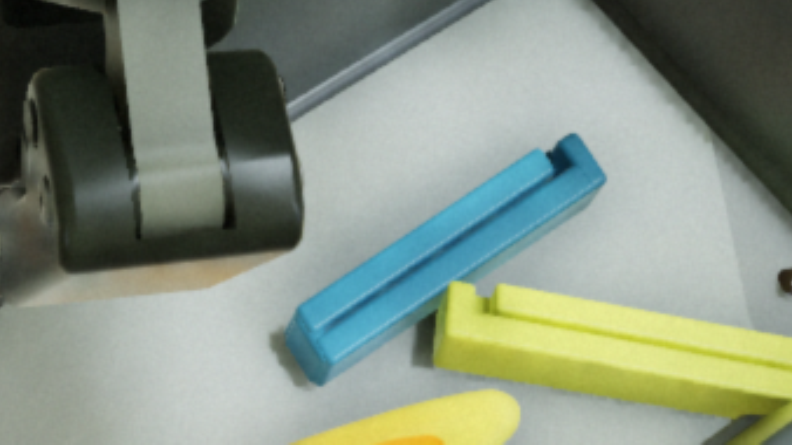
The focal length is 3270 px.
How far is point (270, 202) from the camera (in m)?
0.350
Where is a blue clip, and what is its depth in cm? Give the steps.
Pixel: (415, 272)
Edges: (295, 355), (593, 157)
Size in the image = sqrt((593 - 295)^2 + (355 - 157)^2) = 358 px
Physical size ≈ 6.0 cm
Depth = focal length * physical size / size in the image = 3270 * 6.0 / 358 = 54.8 cm
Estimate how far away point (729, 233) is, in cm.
54.0
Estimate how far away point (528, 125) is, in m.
0.547
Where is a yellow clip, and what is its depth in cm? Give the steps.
Pixel: (748, 366)
Edges: (625, 400), (640, 309)
Size in the image = sqrt((640 - 625)^2 + (400 - 309)^2) = 92 px
Physical size ≈ 1.5 cm
Depth = focal length * physical size / size in the image = 3270 * 1.5 / 92 = 53.3 cm
